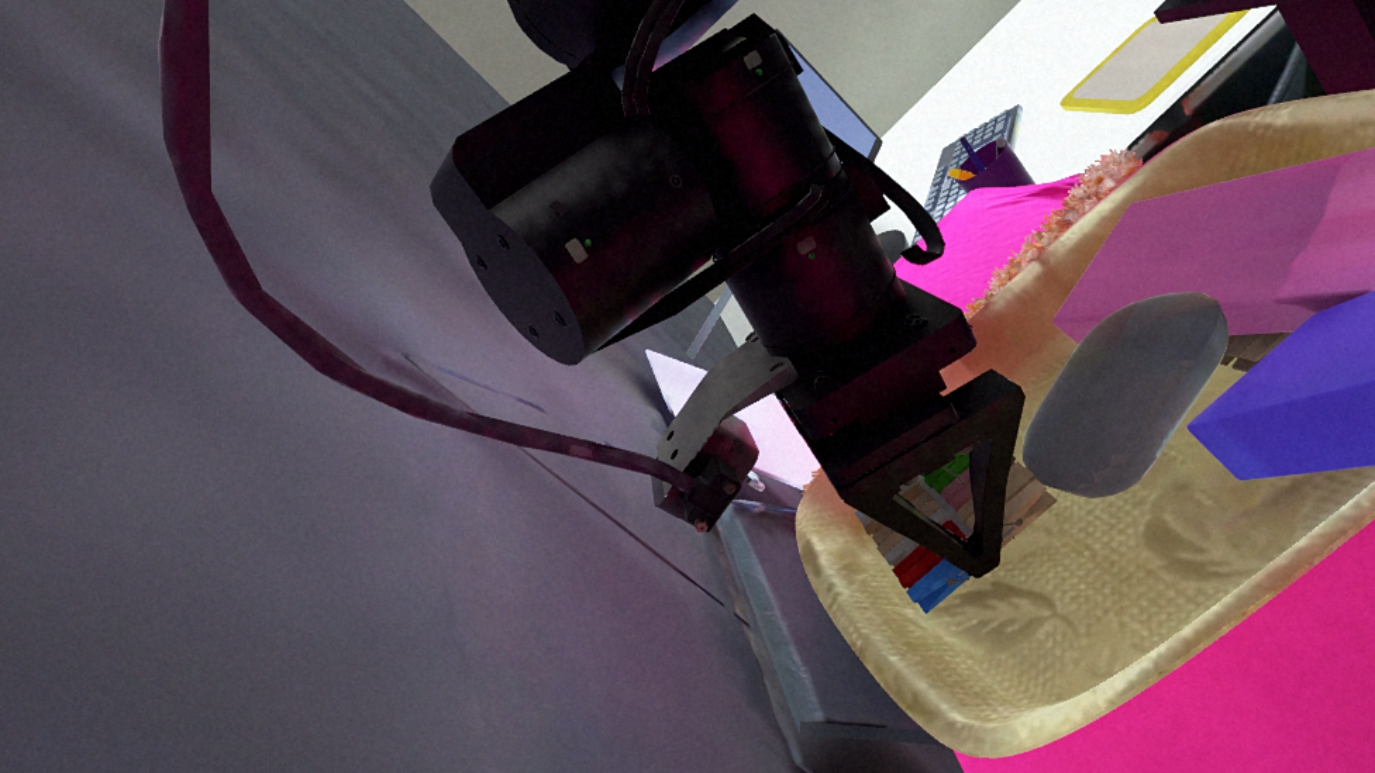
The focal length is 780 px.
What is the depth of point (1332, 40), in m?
0.530
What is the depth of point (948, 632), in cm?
30.5
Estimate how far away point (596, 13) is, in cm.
25.1
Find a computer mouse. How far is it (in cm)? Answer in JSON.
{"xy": [1141, 390], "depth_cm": 28.0}
